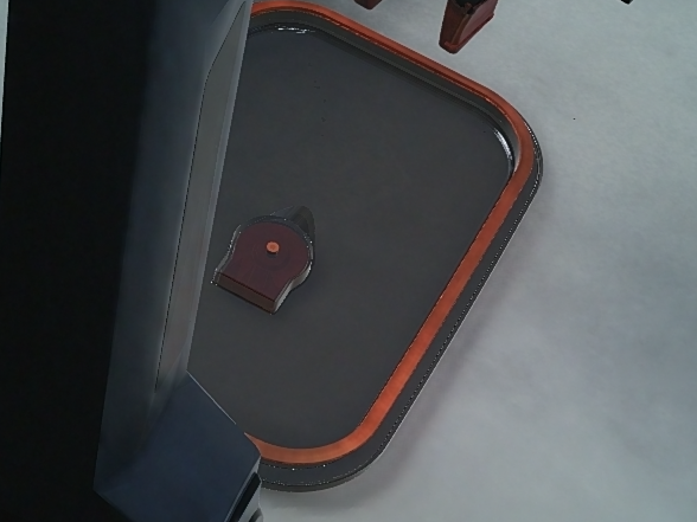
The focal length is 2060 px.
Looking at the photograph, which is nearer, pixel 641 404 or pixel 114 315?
pixel 114 315

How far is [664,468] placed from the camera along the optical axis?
793mm

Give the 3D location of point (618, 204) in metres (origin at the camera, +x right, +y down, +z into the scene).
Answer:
(0.113, -0.024, 0.868)

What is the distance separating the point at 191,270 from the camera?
47.7cm

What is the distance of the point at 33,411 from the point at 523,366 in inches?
14.01

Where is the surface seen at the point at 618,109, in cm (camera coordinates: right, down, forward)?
(11.7, -6.6, 90.0)

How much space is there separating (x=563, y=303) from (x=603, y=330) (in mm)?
20

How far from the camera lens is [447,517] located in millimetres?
763

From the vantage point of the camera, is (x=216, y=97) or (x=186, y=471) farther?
(x=186, y=471)

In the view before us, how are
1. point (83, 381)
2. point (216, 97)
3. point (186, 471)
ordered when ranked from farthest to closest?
1. point (186, 471)
2. point (83, 381)
3. point (216, 97)

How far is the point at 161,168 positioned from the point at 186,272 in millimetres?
58

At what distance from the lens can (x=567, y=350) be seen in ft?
2.684

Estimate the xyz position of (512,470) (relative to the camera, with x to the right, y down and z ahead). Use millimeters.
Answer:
(62, 79, 780)

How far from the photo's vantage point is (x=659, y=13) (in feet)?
3.081

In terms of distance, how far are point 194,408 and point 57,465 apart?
4.2 centimetres

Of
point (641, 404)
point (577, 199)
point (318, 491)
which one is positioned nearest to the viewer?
point (318, 491)

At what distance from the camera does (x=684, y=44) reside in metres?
0.930

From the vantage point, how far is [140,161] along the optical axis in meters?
0.410

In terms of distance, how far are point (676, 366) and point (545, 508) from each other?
91 mm

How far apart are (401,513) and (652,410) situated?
0.116m

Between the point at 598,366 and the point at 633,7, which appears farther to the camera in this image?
the point at 633,7

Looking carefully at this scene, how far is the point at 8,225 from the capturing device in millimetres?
438

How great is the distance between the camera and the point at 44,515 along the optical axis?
1.688 ft
